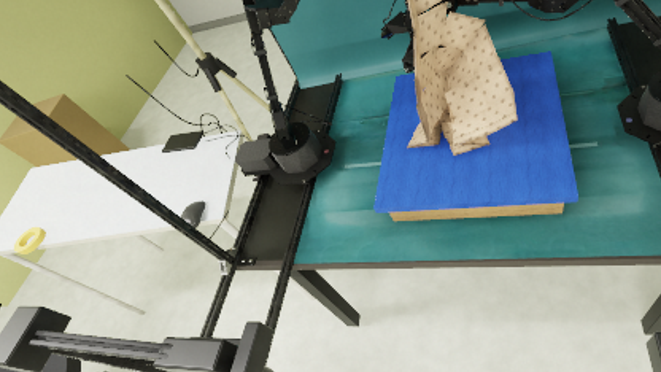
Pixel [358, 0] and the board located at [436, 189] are 66.2 centimeters apart.
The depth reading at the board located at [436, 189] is 82.5 centimeters.
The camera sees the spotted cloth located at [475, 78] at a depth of 80.5 centimeters.
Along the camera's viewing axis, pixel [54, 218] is 157.2 centimeters out.
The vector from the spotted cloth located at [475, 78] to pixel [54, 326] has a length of 85.8 centimeters.
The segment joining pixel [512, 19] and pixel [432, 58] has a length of 47.9 centimeters.
